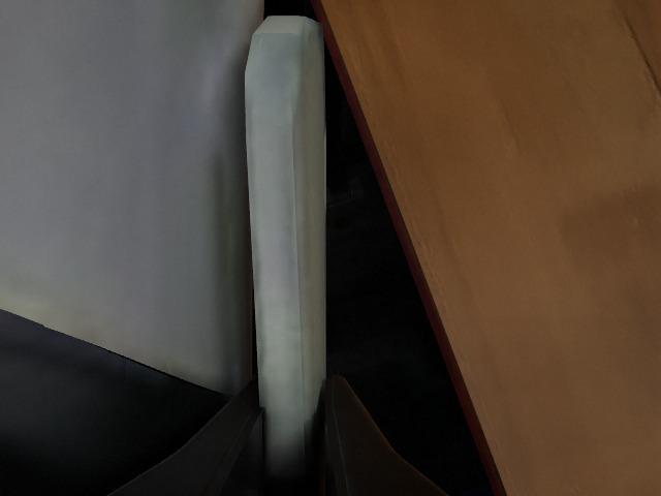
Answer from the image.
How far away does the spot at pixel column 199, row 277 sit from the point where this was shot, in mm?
106 mm
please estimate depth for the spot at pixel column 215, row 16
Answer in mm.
102 mm
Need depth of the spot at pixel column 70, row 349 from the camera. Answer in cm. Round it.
9 cm
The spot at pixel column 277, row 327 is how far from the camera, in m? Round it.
0.10 m
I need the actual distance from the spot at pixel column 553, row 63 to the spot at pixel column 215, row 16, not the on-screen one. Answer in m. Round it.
0.32 m
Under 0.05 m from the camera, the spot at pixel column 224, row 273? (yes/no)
no
